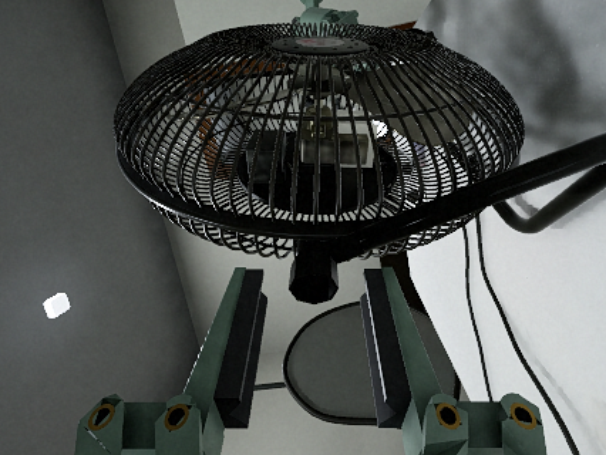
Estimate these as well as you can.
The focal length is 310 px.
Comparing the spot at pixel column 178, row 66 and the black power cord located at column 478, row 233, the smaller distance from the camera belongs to the spot at pixel column 178, row 66.
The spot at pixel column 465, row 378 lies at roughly 0.547 meters from the camera.
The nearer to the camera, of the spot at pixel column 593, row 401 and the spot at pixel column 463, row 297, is the spot at pixel column 593, row 401.
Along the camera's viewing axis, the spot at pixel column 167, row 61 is 0.198 meters out.
